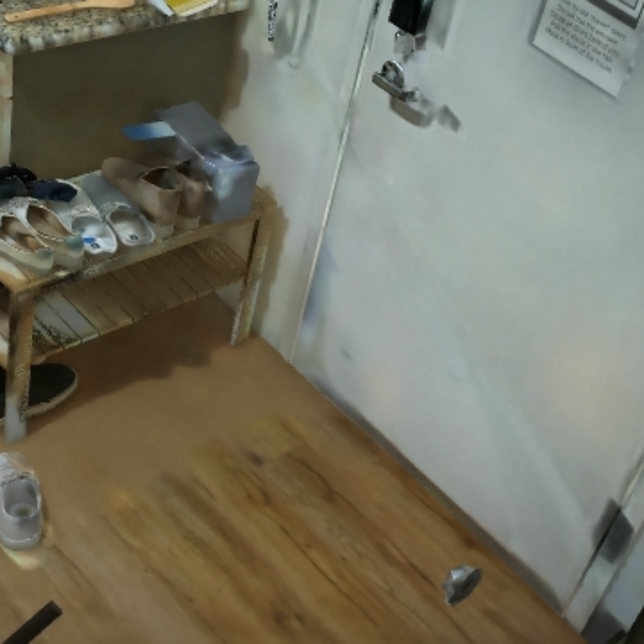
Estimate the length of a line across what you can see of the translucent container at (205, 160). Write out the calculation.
Real size ≈ 30.6 cm
Endpoints: (159, 109), (250, 208)
Size in the image = √((250 − 159)² + (208 − 109)²) = 134 px
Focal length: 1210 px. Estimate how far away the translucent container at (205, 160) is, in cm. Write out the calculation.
Depth = focal length × real size / size in the image = 1210 × 30.6 / 134 = 276.3 cm
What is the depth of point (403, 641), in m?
2.532
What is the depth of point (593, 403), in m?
2.395
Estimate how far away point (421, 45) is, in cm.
241.1
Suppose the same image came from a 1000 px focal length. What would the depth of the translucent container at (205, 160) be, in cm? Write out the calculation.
Depth = focal length × real size / size in the image = 1000 × 30.6 / 134 = 228.4 cm
